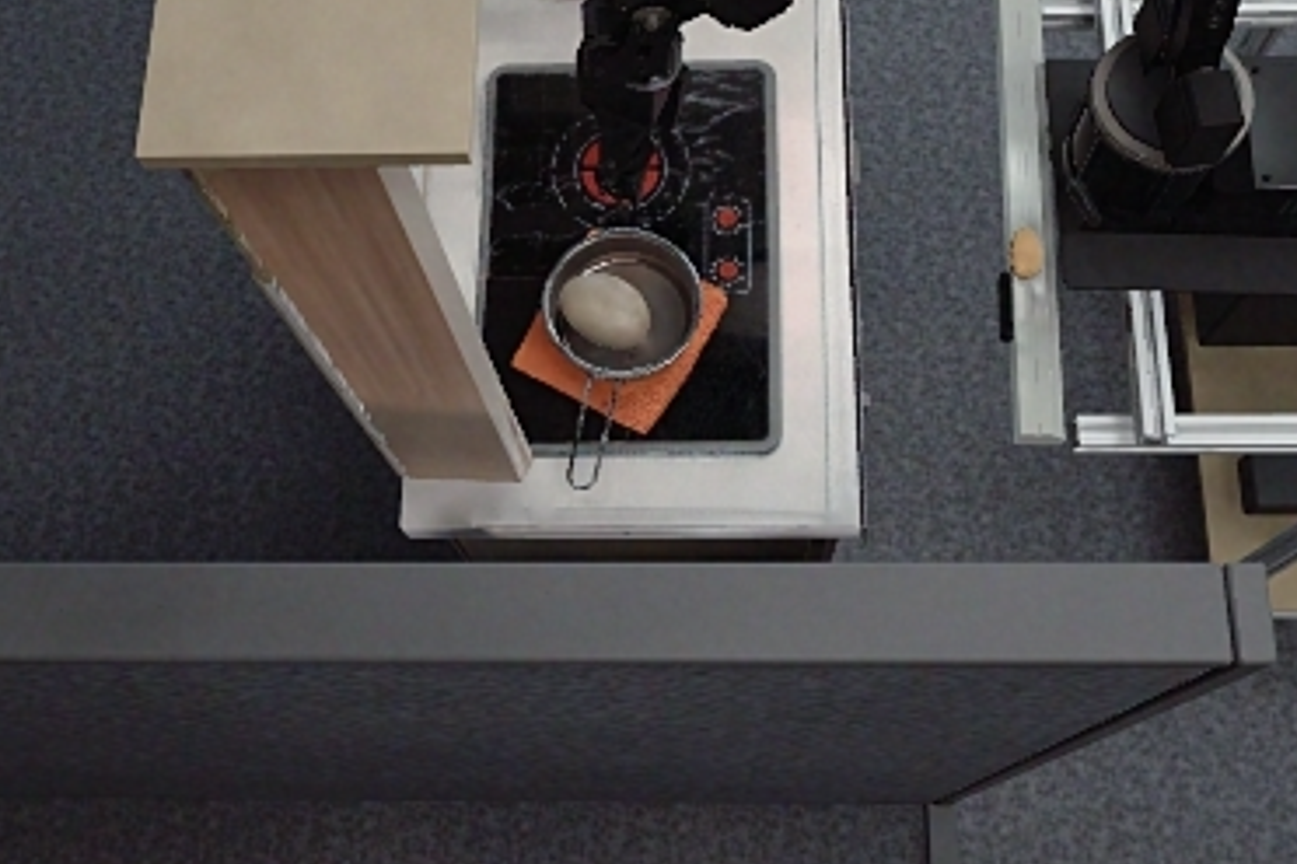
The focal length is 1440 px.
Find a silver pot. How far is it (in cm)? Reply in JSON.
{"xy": [672, 313], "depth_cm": 91.4}
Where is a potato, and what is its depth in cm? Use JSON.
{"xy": [624, 320], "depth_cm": 87.6}
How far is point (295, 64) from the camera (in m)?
0.49
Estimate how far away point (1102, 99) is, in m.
0.84
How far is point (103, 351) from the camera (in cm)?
163.2
